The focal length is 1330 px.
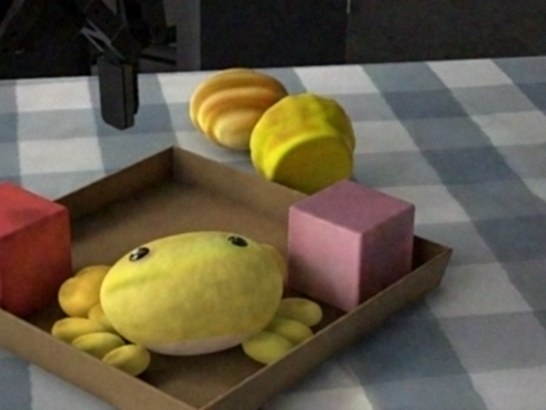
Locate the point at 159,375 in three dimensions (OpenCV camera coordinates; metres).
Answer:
(-0.055, 0.083, 0.645)

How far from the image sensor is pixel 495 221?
0.807 metres

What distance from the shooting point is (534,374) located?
65.9cm

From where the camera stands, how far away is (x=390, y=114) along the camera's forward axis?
95.5 centimetres

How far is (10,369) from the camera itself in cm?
65.4

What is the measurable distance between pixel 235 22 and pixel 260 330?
61.1 centimetres

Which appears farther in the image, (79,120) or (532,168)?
(79,120)

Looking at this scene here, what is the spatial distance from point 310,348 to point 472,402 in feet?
0.266

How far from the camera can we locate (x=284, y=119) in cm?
80.5

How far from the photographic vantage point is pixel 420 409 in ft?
2.068

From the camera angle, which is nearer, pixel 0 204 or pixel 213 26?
pixel 0 204

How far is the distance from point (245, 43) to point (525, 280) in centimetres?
55.3

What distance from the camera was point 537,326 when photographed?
2.295ft

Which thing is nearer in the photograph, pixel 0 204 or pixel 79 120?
pixel 0 204

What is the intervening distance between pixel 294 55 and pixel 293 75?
232 mm

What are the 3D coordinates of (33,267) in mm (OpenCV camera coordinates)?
(-124, 32, 686)

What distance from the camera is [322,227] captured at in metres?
0.691
